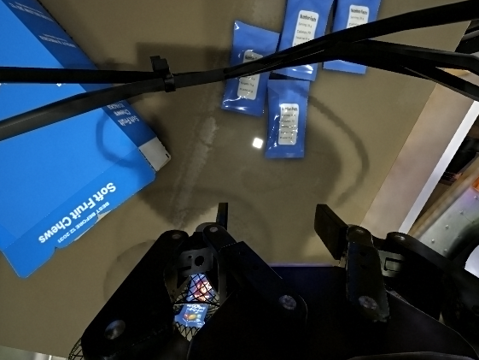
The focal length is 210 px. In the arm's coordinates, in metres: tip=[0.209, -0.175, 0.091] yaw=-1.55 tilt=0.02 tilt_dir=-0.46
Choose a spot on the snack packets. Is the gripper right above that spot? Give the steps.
Snack packets: pixel (279, 111)
Going straight down, the gripper lands at: (255, 175)
Offset right in the picture ≈ 0.023 m
Offset up in the picture ≈ 0.081 m
Picture right, in the arm's axes = (cos(yaw), sin(yaw)) = (cos(-1.55), sin(-1.55)) = (0.021, -1.000)
Picture up, in the arm's axes = (-sin(yaw), cos(yaw)) = (1.000, 0.021)
Move = offset right × picture right + offset up × picture up = 0.023 × (0.021, -1.000) + 0.081 × (1.000, 0.021) = (0.081, -0.021) m
Target = tip + move = (0.209, -0.175) + (0.081, -0.021) = (0.290, -0.196) m
Distance to move = √(0.081² + (-0.021)²) = 0.084 m
Lined up (within 0.02 m)? 0.084 ≥ 0.02, so no
